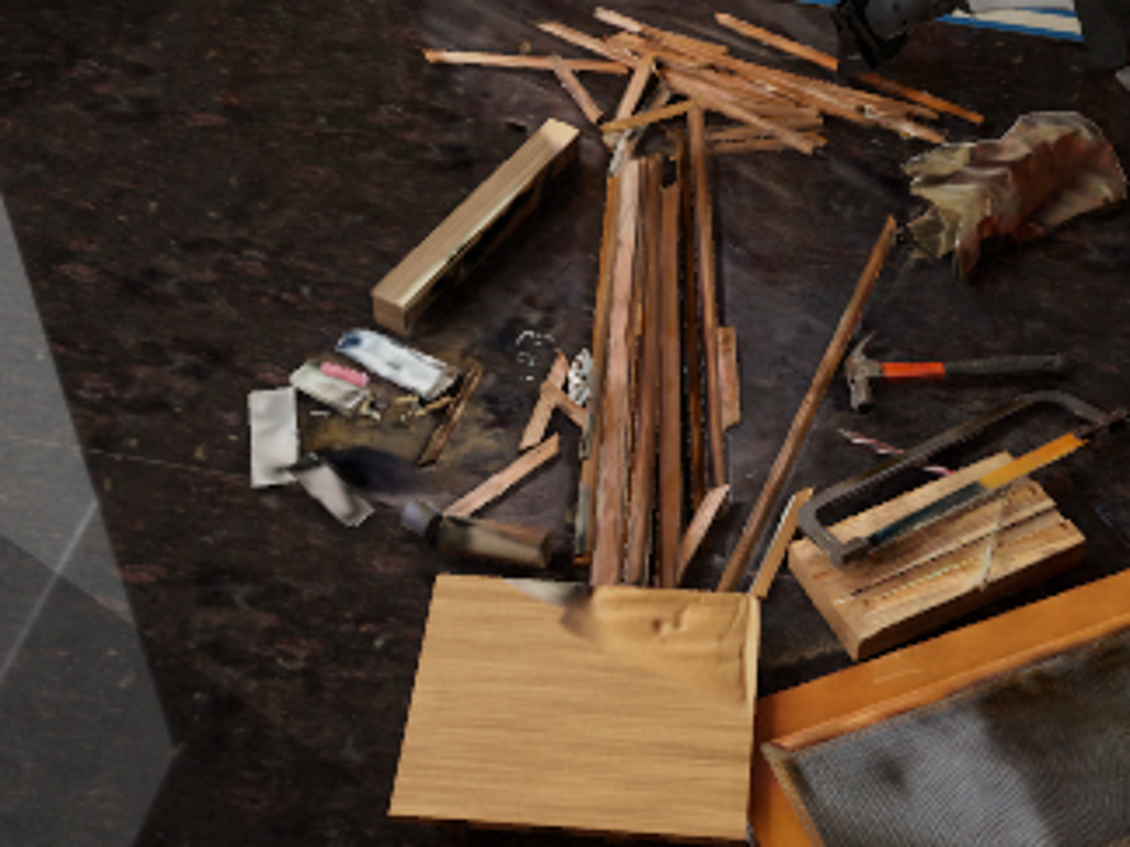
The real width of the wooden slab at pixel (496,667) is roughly 1.1 ft.
